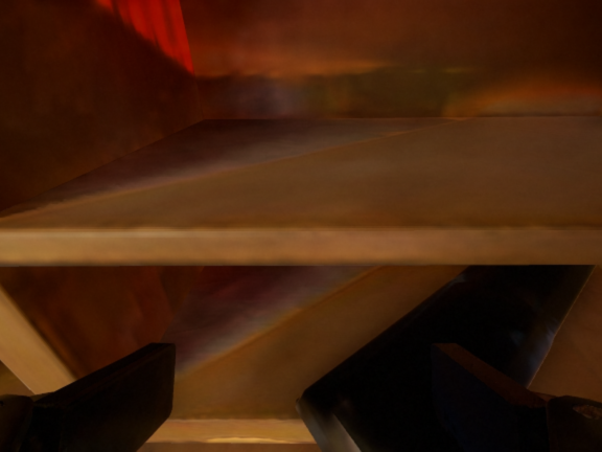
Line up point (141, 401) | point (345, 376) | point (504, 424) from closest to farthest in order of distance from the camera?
point (504, 424) → point (141, 401) → point (345, 376)

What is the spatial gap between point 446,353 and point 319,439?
5.3 centimetres

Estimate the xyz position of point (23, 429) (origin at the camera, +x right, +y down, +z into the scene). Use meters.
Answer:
(-0.041, 0.031, 0.045)

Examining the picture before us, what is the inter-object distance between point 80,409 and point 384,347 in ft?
0.289

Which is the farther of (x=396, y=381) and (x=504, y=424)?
(x=396, y=381)

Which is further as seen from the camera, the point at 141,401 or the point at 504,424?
the point at 141,401

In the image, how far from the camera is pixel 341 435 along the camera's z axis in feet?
0.254

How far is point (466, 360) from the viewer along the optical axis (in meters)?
0.066

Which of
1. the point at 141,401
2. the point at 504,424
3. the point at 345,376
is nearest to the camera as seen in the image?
the point at 504,424

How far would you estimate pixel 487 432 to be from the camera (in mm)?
52

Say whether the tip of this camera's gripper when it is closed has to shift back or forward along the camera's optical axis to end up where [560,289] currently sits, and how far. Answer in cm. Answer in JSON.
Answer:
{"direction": "forward", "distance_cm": 3.0}

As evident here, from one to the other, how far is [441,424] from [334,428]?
31mm

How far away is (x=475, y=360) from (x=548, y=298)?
3.67 inches

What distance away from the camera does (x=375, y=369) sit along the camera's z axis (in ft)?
0.300

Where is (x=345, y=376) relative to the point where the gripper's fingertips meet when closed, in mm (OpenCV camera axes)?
(14, 5, -2)

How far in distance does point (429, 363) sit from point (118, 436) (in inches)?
3.56

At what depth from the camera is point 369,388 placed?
86mm

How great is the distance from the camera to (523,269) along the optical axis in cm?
13.8

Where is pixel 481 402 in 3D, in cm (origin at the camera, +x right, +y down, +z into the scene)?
(4.0, 3.9, 5.5)

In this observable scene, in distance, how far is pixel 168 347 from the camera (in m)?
0.084

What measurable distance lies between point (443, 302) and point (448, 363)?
0.054m

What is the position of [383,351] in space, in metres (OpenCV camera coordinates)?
(0.032, 0.048, 0.099)

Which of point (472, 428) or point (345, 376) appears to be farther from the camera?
point (345, 376)

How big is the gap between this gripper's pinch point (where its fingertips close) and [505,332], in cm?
7.9

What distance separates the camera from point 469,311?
0.110m

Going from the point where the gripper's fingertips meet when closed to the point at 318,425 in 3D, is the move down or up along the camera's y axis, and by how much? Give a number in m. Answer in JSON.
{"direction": "down", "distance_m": 0.017}

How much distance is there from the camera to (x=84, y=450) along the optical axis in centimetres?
5.6
